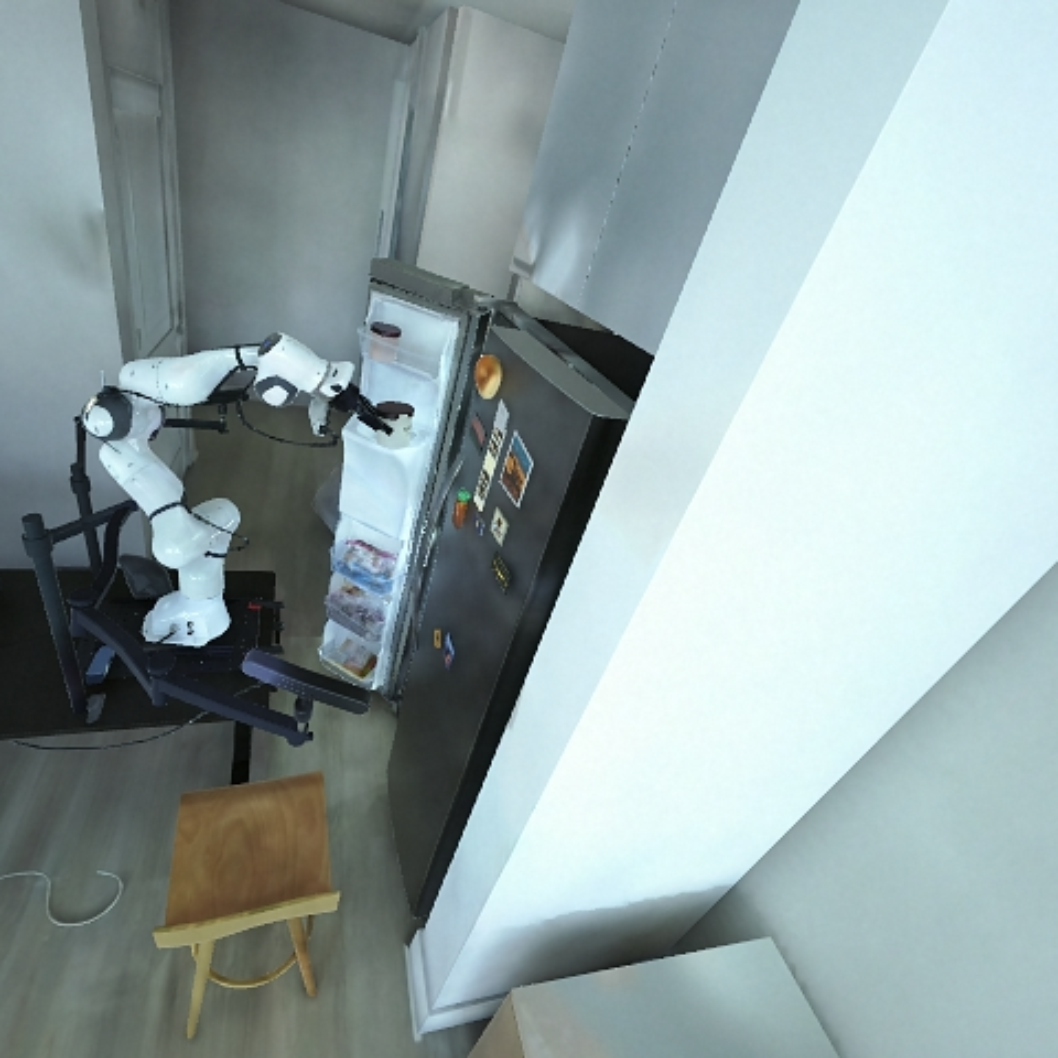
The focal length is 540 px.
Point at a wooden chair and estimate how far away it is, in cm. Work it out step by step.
Position in the image: (265, 856)
Opposite edges: (229, 786), (255, 987)
Span in pixels = √((255 − 229)² + (987 − 786)²) = 203 px
Physical span ≈ 53.1 cm
Distance = focal length × physical span ÷ span in pixels = 540 × 53.1 ÷ 203 = 141.3 cm
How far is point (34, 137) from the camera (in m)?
1.660
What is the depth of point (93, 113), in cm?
166.8
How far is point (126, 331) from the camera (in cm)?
209.1
